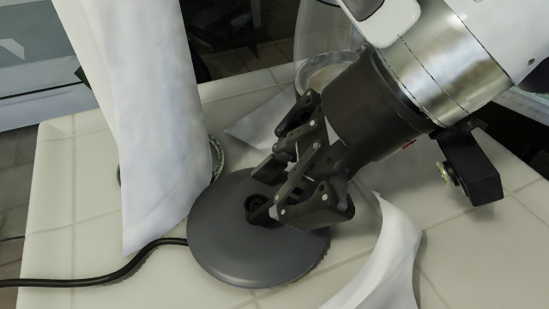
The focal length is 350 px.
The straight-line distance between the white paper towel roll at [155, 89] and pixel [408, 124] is 8 inches.
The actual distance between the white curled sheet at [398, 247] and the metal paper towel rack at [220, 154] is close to 10 inches.
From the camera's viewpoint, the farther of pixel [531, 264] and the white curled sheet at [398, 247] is pixel [531, 264].
